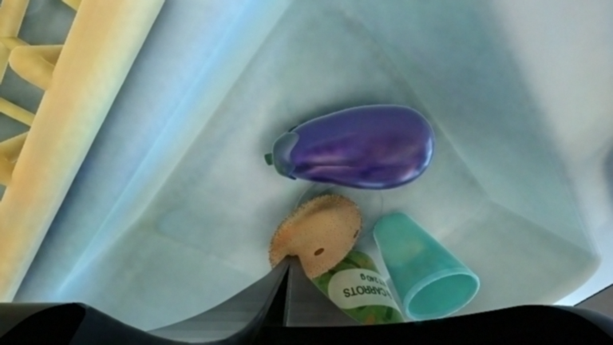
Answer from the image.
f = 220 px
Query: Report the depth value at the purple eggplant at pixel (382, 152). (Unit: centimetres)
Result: It's 8.6 cm away.
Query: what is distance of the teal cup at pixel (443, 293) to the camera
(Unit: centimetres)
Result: That's 13.1 cm.
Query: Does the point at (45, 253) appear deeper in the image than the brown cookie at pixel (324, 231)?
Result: nope
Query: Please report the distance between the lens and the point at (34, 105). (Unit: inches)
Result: That's 3.5 in.
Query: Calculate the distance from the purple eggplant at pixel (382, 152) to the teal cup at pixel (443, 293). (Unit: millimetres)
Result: Roughly 104 mm in a straight line.
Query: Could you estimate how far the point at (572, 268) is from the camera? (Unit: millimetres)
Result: Roughly 124 mm.
